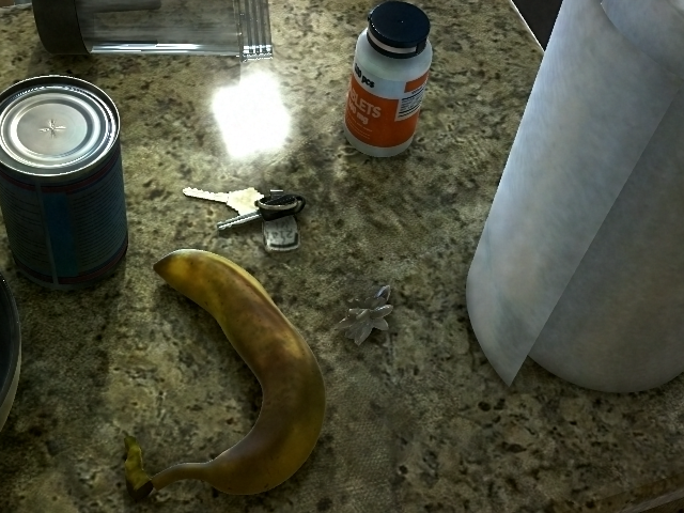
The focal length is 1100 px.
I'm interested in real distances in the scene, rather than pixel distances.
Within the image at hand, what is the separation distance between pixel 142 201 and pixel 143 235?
2.8cm

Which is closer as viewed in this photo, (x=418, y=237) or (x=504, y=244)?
(x=504, y=244)

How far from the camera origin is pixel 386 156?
767 millimetres

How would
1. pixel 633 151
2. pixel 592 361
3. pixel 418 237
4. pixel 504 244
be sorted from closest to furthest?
pixel 633 151 → pixel 504 244 → pixel 592 361 → pixel 418 237

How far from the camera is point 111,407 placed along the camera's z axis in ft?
2.089

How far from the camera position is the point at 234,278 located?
0.659m

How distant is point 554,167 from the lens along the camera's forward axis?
0.534 m

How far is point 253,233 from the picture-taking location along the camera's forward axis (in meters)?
0.720

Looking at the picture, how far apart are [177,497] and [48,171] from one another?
0.632 feet

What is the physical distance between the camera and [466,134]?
0.791 meters

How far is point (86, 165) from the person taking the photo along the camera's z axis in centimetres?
59.8

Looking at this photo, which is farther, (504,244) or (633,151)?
(504,244)

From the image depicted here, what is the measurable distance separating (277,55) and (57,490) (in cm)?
36.7

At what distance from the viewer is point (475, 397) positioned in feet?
2.186

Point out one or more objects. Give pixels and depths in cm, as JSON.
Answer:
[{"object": "blue can", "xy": [73, 201], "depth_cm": 60.9}]

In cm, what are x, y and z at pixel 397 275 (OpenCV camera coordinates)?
(3.6, 1.2, 71.3)

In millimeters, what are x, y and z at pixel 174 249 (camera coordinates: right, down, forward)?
(-108, -4, 706)

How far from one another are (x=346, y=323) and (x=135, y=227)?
0.156 m
